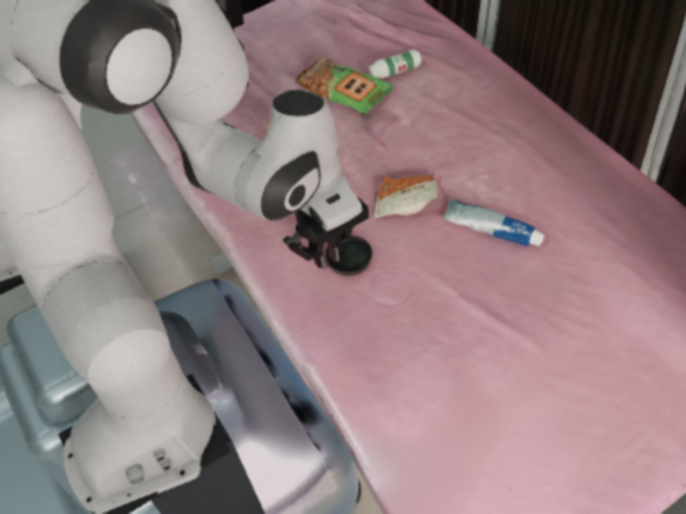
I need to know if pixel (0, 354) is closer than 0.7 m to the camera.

no

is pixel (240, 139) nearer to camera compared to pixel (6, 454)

yes

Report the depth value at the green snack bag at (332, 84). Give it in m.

The depth is 1.58 m.

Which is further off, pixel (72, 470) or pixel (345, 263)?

Looks like pixel (345, 263).

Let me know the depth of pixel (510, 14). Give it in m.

Estimated at 1.61 m.

